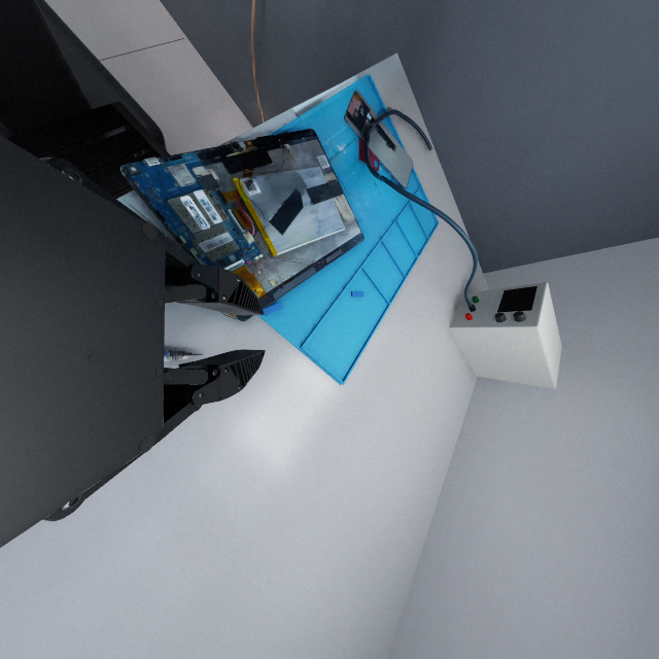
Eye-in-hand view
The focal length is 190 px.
How far off is pixel (x=405, y=202) from whoever took this picture, in cm? Roughly is fine. Just the number.
39
Pick the farther one: pixel (x=477, y=85) or the thick dark cable seen at (x=390, y=112).
pixel (x=477, y=85)
What's the camera depth reading for the silicone work mat seen at (x=342, y=324), in cm? Roughly is fine. Just the number.
30
Which is closer: pixel (x=246, y=242), pixel (x=578, y=167)?
pixel (x=246, y=242)
Pixel (x=8, y=101) or the opened tablet seen at (x=191, y=209), farther from camera?
pixel (x=8, y=101)
Which one's nearer, pixel (x=205, y=164) or pixel (x=654, y=113)?
pixel (x=205, y=164)
Estimate the real-world distance between the thick dark cable seen at (x=390, y=112) and the opened tablet seen at (x=191, y=209). Report lengths in cm. Roughly is fine. Just the number.
40
